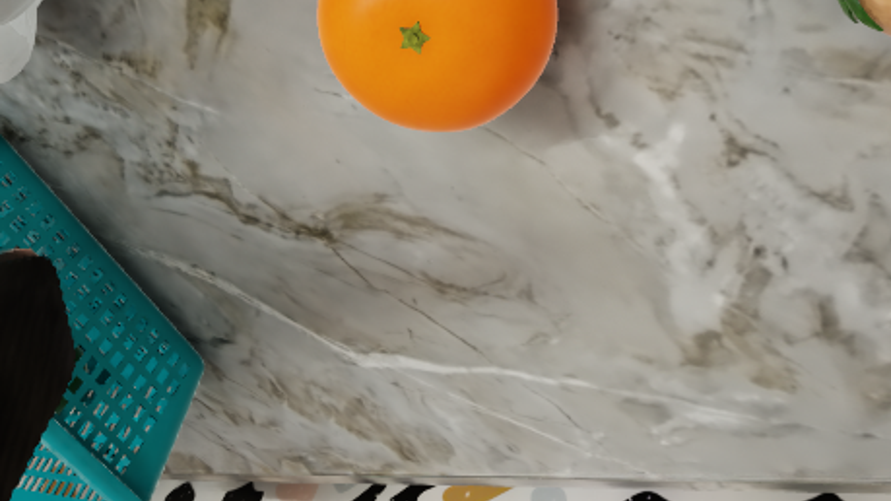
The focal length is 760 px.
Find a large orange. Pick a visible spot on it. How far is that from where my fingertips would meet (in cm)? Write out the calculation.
Where the fingertips would meet: at (483, 303), depth ≈ 7.0 cm
Large orange: at (447, 6), depth ≈ 20.8 cm
Ahead = object depth − fingertip depth = 20.8 − 7.0 = 13.8 cm
Right of the fingertips ≈ -1.2 cm
Down from the fingertips ≈ -5.5 cm
Distance = √(ahead² + right² + down²) = √(13.8² + (-1.2)² + (-5.5)²) = 14.9 cm
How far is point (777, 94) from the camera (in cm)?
24.1
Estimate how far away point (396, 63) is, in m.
0.216
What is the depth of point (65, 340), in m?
0.070
